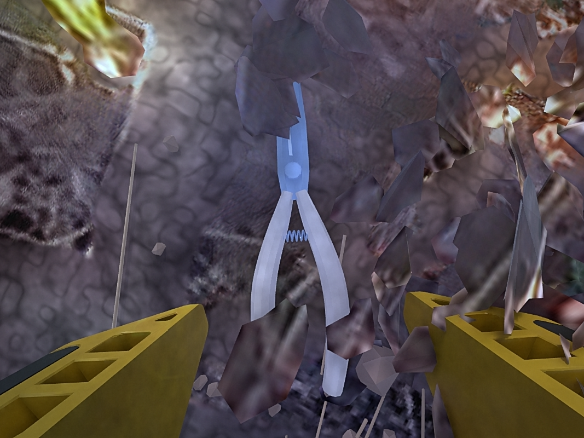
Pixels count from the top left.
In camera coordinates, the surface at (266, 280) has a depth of 112 millimetres.
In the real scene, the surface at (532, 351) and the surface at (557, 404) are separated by 24 millimetres, point to point.
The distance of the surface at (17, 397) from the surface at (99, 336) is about 22 millimetres.
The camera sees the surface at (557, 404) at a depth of 36 millimetres.
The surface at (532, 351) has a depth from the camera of 54 millimetres.
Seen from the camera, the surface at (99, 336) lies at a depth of 71 millimetres.
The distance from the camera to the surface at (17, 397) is 50 millimetres.
